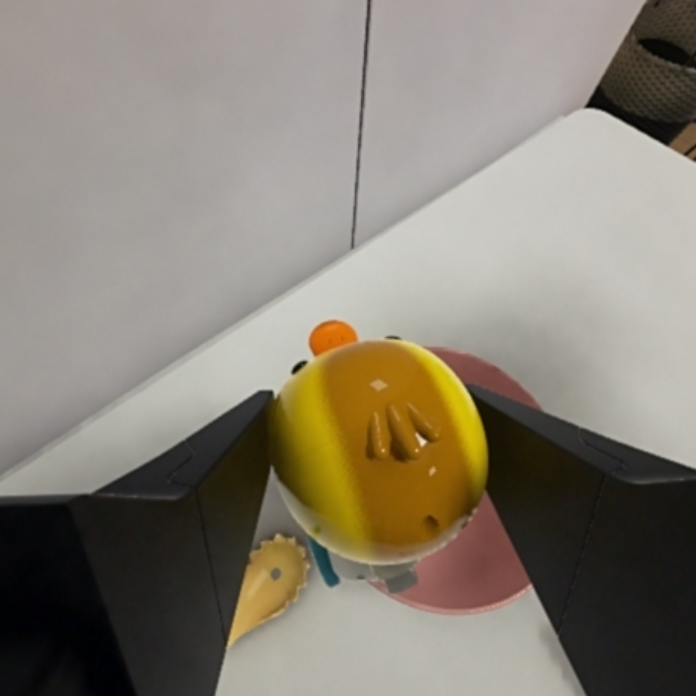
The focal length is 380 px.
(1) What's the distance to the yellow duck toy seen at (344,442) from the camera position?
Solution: Estimated at 0.069 metres.
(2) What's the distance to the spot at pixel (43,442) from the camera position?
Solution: Estimated at 0.283 metres.
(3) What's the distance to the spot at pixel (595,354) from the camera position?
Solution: Estimated at 0.339 metres.
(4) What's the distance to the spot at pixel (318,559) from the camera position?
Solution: Estimated at 0.141 metres.
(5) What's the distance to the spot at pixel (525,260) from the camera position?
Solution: Estimated at 0.382 metres.
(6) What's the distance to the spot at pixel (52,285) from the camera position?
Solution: Estimated at 0.200 metres.
